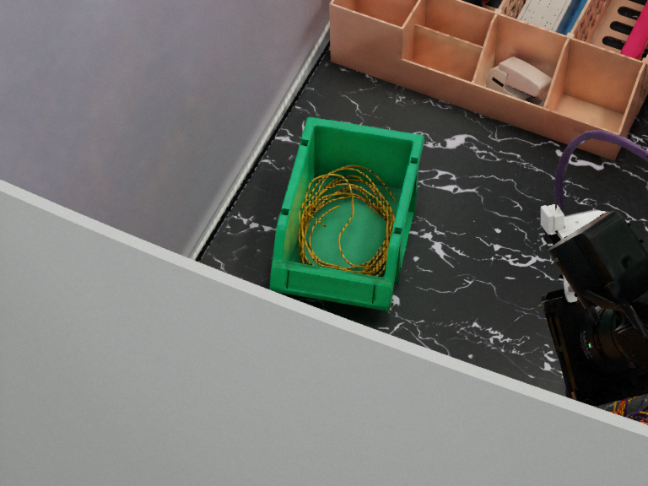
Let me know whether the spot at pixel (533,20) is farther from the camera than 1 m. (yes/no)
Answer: yes
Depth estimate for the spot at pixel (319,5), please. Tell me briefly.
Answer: Measured from the camera, the spot at pixel (319,5) is 2.12 m away.
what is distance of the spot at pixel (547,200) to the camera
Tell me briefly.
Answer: The spot at pixel (547,200) lies at roughly 2.00 m from the camera.
